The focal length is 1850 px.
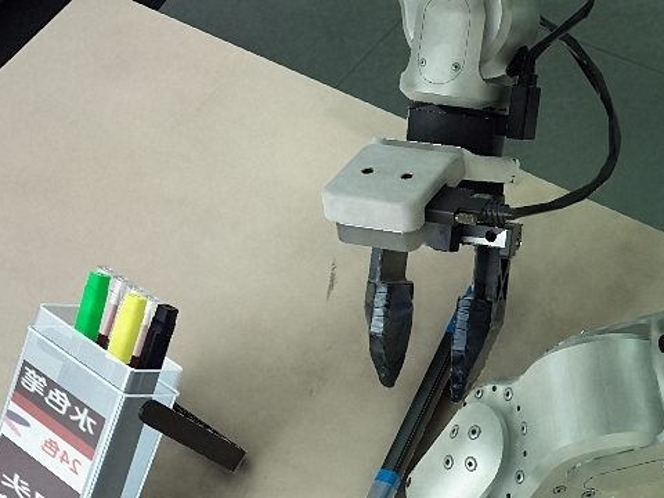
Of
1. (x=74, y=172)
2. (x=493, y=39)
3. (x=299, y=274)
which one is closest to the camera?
(x=493, y=39)

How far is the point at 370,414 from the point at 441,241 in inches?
4.34

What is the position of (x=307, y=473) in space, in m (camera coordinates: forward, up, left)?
(0.925, -0.112, 0.012)

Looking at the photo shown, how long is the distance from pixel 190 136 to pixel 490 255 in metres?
0.277

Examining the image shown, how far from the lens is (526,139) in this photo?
88.7 cm

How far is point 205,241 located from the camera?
104.7 centimetres

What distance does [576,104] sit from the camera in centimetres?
212.4

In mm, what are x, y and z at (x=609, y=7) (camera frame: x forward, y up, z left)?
(2210, 288, -330)

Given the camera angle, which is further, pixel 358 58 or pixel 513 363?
pixel 358 58

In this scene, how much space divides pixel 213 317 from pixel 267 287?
3.4 centimetres

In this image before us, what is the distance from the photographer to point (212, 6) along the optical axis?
7.917 ft

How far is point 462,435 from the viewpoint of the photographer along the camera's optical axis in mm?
710

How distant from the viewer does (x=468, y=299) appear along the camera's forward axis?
0.890 metres

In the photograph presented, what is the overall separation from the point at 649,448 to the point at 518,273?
1.036 feet

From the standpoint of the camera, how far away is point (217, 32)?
237.7cm

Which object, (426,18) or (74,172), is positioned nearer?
(426,18)

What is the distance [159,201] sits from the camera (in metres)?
1.078

